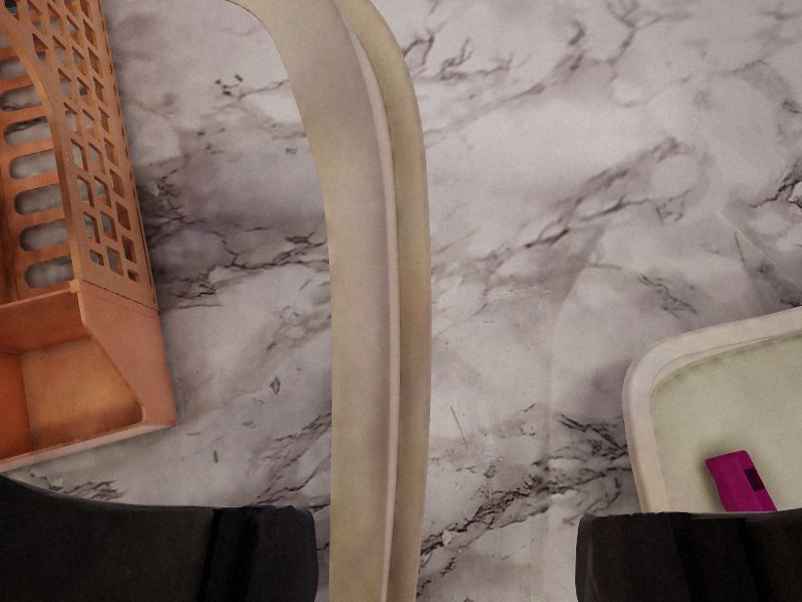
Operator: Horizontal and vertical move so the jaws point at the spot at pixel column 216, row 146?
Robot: 0.149 metres left, 0.004 metres up
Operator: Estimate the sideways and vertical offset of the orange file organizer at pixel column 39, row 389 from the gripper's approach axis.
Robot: 0.240 metres left, 0.123 metres down
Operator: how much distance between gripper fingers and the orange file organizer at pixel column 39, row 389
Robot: 0.362 metres
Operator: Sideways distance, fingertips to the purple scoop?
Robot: 0.159 metres right
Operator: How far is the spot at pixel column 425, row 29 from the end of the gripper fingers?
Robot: 0.393 metres
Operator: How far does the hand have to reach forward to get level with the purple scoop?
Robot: 0.198 metres
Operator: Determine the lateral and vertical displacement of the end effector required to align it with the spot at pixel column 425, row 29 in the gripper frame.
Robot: 0.013 metres left, 0.075 metres up
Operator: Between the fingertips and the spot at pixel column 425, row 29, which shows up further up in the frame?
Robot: the spot at pixel column 425, row 29
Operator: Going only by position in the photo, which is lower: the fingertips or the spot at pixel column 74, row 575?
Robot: the spot at pixel column 74, row 575
